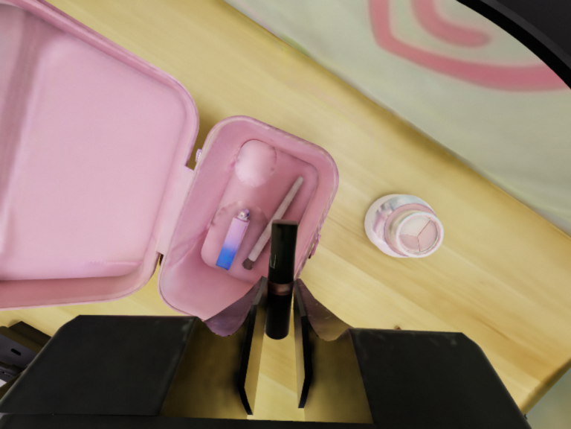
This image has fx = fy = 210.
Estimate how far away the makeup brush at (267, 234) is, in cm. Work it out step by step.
True span: about 13.9 cm
Edges: (245, 268), (304, 179)
Apparent span = sqrt((304 - 245)^2 + (268 - 179)^2) = 107 px
Depth = focal length * true span / apparent span = 210 * 13.9 / 107 = 27.3 cm
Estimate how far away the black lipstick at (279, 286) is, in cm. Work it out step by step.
True span: about 8.0 cm
Edges: (275, 339), (285, 219)
Apparent span = sqrt((285 - 275)^2 + (339 - 219)^2) = 120 px
Depth = focal length * true span / apparent span = 210 * 8.0 / 120 = 14.0 cm
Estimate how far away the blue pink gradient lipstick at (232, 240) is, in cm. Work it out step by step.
True span: about 8.3 cm
Edges: (222, 268), (245, 208)
Apparent span = sqrt((245 - 222)^2 + (268 - 208)^2) = 64 px
Depth = focal length * true span / apparent span = 210 * 8.3 / 64 = 27.2 cm
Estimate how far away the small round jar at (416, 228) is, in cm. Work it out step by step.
True span: about 4.8 cm
Edges: (411, 256), (420, 210)
Apparent span = sqrt((420 - 411)^2 + (256 - 210)^2) = 47 px
Depth = focal length * true span / apparent span = 210 * 4.8 / 47 = 21.4 cm
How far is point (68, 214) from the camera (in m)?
0.168
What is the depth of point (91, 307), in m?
0.313
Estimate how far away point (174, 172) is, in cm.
19.1
